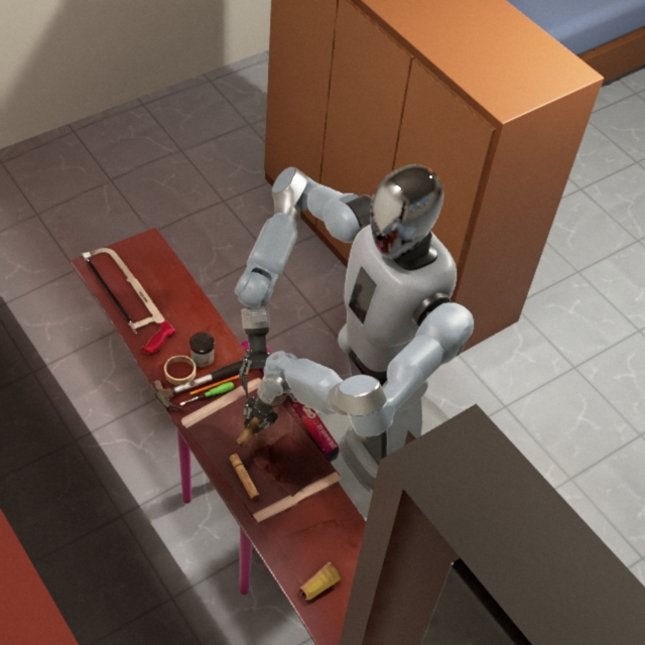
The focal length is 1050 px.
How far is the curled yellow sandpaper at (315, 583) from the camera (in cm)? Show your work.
Physical span: about 10.6 cm
Edges: (301, 593), (336, 570)
Apparent span = sqrt((336 - 301)^2 + (593 - 570)^2) = 42 px
Distance = focal length * physical span / apparent span = 1050 * 10.6 / 42 = 265.0 cm
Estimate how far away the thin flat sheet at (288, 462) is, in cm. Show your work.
Physical span: about 15.2 cm
Edges: (270, 445), (309, 481)
Apparent span = sqrt((309 - 270)^2 + (481 - 445)^2) = 53 px
Distance = focal length * physical span / apparent span = 1050 * 15.2 / 53 = 301.1 cm
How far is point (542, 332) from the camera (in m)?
4.141
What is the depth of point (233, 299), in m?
4.128
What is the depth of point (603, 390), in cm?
398.4
